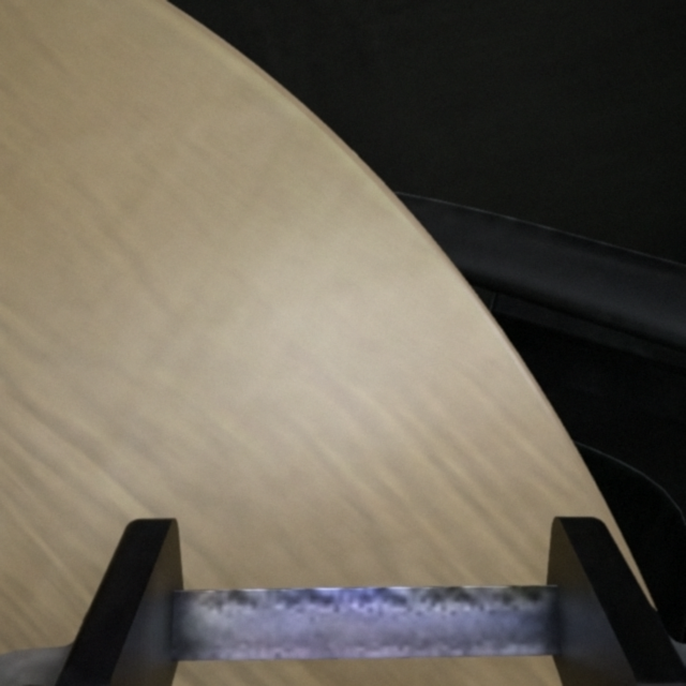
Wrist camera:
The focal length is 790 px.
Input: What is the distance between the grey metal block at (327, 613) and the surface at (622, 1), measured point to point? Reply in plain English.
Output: Looks like 124.0 centimetres.
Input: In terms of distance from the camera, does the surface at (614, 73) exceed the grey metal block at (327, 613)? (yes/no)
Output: Yes
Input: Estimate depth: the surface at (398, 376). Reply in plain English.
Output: Estimated at 25.2 centimetres.
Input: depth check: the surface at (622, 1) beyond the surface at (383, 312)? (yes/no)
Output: Yes
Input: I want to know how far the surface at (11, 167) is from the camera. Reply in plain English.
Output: Depth: 27.9 centimetres.
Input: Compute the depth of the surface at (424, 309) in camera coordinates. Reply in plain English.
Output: The depth is 25.8 centimetres.
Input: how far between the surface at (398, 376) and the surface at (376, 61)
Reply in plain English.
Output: It's about 97.4 centimetres.
